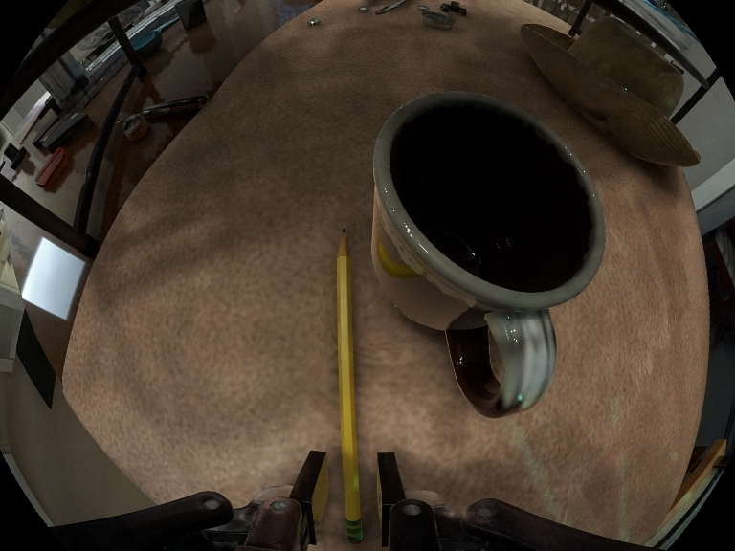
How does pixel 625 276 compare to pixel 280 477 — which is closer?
pixel 280 477

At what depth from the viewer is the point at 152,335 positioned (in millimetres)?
130

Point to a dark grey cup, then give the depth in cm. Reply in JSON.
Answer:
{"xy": [187, 15], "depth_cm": 24.5}

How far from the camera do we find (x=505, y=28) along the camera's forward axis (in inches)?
10.91

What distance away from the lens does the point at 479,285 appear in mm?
57

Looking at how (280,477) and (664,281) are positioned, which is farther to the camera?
(664,281)

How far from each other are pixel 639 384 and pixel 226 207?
0.321m

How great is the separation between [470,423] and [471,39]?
39.6 centimetres

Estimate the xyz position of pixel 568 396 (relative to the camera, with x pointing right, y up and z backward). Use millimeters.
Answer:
(122, -73, -128)

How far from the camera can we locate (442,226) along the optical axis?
150mm

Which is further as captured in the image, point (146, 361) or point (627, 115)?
point (627, 115)

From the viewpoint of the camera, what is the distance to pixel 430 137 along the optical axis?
0.093 m

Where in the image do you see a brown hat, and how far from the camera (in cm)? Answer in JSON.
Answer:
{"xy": [604, 84], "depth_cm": 14.6}

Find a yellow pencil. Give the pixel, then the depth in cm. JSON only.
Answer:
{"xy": [345, 308], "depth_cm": 13.5}

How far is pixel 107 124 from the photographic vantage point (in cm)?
16.6

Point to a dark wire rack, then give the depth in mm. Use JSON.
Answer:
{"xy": [89, 246], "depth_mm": 141}

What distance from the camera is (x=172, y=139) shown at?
0.601 feet

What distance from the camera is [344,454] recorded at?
0.114 meters

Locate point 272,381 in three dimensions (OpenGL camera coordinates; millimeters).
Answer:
(-48, -53, -128)

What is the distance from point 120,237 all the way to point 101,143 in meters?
0.124

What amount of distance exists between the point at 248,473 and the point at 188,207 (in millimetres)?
165
